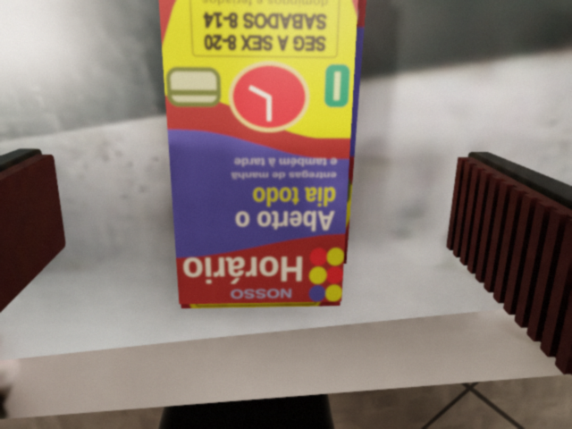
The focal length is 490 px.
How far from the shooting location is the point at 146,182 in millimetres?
178

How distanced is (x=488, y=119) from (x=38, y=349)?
19.5 centimetres

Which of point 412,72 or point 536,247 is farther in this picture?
point 412,72

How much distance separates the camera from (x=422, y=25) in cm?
16.6

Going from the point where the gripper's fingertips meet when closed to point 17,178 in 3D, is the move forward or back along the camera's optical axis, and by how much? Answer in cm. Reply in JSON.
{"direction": "back", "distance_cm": 3.5}

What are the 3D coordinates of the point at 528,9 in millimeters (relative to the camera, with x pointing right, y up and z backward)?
(82, 69, -166)

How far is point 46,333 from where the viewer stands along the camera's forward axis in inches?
7.73

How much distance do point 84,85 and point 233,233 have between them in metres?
0.08

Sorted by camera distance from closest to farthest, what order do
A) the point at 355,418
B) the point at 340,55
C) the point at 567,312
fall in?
the point at 567,312 → the point at 340,55 → the point at 355,418

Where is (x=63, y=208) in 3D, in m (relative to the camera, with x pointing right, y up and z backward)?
(-0.081, 0.002, -0.180)

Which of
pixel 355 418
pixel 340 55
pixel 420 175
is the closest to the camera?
pixel 340 55

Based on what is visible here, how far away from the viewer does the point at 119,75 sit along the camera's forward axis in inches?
6.53

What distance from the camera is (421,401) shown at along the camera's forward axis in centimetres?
128.5

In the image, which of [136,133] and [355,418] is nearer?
[136,133]

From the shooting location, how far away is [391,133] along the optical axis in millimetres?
177

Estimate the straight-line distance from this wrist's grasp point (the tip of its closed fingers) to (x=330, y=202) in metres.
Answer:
0.03

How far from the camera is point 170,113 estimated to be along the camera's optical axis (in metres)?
0.13

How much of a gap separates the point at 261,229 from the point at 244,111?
34 mm

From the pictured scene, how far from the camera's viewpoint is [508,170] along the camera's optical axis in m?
0.09

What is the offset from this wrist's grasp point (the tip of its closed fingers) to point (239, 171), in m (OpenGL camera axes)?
(-0.006, 0.005, -0.014)

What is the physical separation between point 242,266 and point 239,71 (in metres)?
0.06

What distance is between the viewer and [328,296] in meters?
0.15

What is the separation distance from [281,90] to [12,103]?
9.8 centimetres

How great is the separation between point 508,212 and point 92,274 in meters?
0.15

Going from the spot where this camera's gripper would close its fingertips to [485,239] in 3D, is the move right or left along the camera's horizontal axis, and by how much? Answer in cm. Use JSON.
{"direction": "right", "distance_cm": 4.5}

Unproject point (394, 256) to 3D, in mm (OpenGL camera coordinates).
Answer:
(43, -16, -193)

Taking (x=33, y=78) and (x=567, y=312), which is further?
(x=33, y=78)
